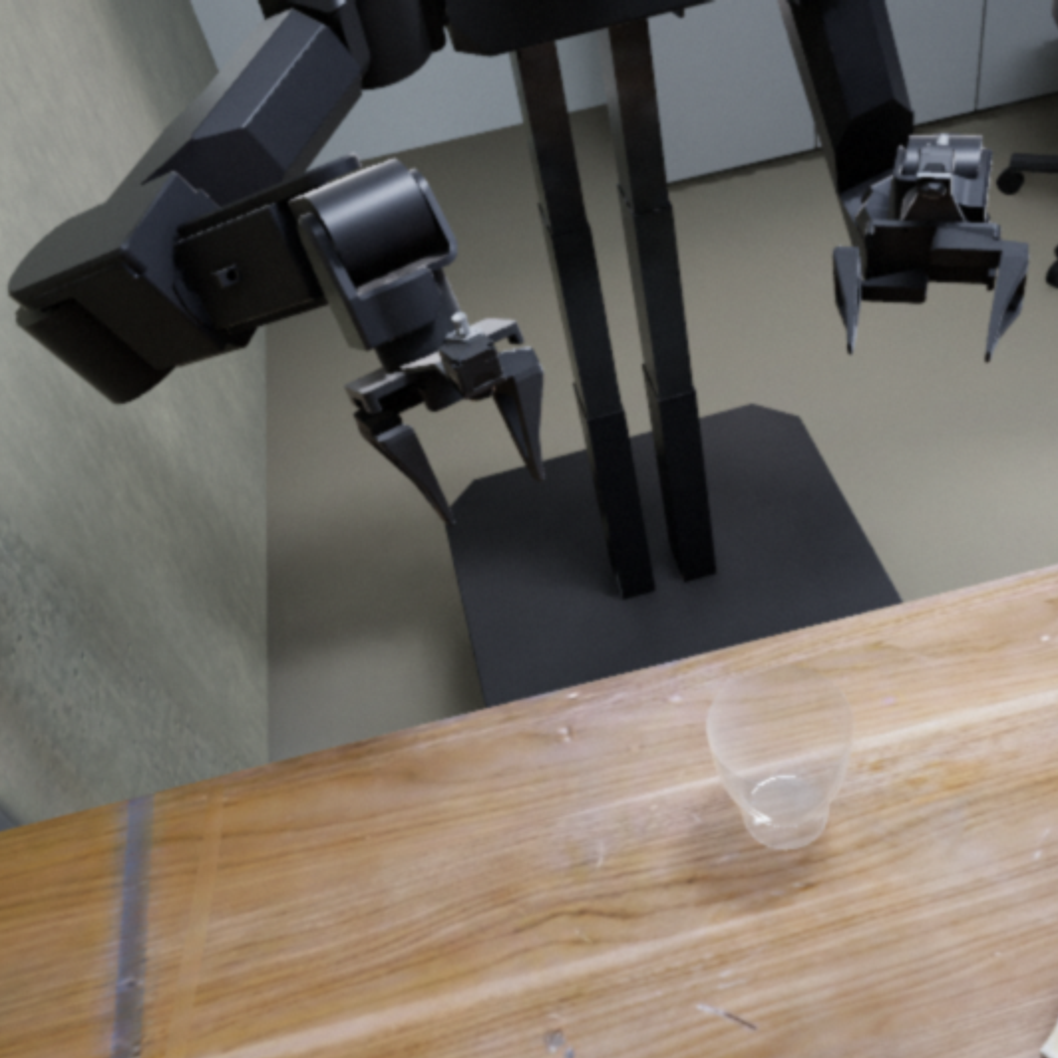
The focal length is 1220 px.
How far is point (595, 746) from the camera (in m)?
0.883
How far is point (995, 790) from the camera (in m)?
0.817
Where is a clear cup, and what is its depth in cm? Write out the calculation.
Location: (776, 724)
Endpoints: (748, 670), (825, 823)
Size in the image = √((825 - 748)² + (823 - 670)²) = 171 px
Physical size ≈ 11.3 cm
Depth = focal length × physical size / size in the image = 1220 × 11.3 / 171 = 80.6 cm
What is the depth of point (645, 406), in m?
2.460
